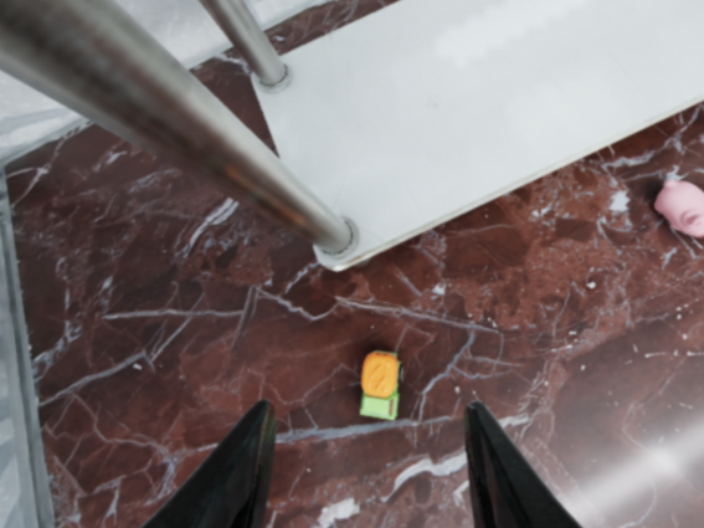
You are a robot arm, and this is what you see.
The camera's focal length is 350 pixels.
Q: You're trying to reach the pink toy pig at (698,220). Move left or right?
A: Right.
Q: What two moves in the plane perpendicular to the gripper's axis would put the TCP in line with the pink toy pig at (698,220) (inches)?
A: 9.2 inches to the right, 0.6 inches down.
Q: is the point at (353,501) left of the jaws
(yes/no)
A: Yes.
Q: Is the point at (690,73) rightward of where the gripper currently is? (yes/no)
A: Yes.
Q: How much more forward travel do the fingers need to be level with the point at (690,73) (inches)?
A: 8.1 inches.
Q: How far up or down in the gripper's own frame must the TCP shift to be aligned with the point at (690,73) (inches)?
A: 3.3 inches up.
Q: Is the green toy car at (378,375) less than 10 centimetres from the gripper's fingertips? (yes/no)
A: No.
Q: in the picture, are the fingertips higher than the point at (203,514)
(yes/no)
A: Yes.
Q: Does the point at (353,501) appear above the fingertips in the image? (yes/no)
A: No.
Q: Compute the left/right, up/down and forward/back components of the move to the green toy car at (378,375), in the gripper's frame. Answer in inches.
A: 0.2 inches to the left, 4.5 inches down, 4.8 inches forward.
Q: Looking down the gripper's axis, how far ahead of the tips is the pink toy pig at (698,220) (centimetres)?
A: 16.6 centimetres.
